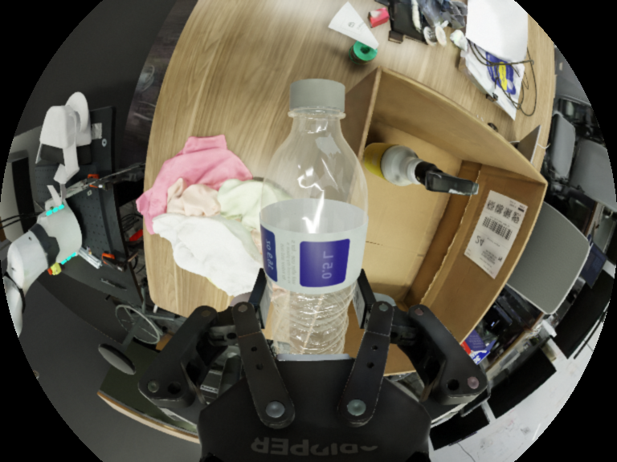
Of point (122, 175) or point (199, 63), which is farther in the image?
point (122, 175)

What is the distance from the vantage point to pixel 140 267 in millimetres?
1275

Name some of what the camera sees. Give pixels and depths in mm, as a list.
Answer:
- white cloth (222,240): 382 mm
- peach cloth (207,200): 369 mm
- spray bottle (393,168): 291 mm
- clear plastic bottle (301,253): 100 mm
- pink cloth (200,168): 400 mm

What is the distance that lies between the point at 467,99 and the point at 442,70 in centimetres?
10.4

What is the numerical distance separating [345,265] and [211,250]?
13.95 inches

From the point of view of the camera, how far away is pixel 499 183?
0.992ft

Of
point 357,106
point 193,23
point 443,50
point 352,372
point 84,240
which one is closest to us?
point 352,372

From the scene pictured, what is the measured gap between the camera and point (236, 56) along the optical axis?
0.316 meters

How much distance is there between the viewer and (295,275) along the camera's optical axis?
0.106 metres

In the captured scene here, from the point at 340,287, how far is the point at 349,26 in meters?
0.440

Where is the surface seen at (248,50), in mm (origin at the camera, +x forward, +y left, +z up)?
(313, 122, 368)

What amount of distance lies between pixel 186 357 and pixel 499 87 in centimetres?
78.0

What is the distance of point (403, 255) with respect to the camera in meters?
0.524

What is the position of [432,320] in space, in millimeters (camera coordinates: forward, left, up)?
(86, -61, -44)

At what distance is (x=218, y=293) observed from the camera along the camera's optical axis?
0.550m

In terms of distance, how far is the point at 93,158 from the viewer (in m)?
0.316

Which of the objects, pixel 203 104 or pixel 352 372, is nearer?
pixel 352 372

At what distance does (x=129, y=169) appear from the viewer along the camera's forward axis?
388 millimetres
